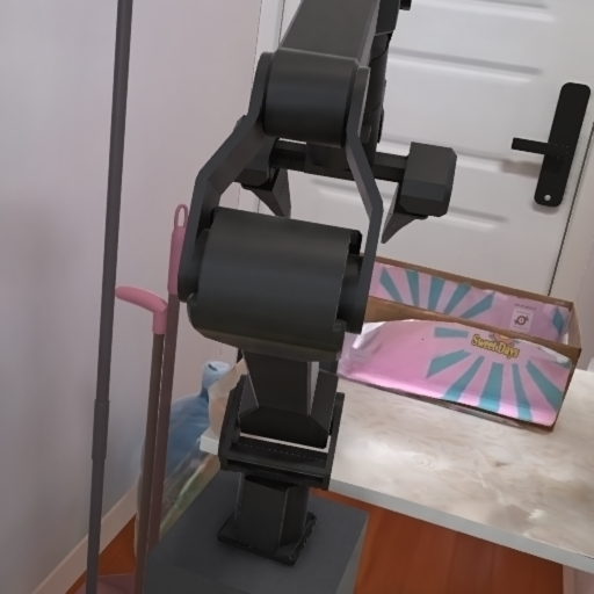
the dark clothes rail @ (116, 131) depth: 86.5 centimetres
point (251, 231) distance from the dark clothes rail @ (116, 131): 61.0 centimetres
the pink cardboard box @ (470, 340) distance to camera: 82.2 centimetres
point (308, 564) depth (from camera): 56.5 centimetres
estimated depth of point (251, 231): 31.1 centimetres
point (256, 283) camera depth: 30.5 centimetres
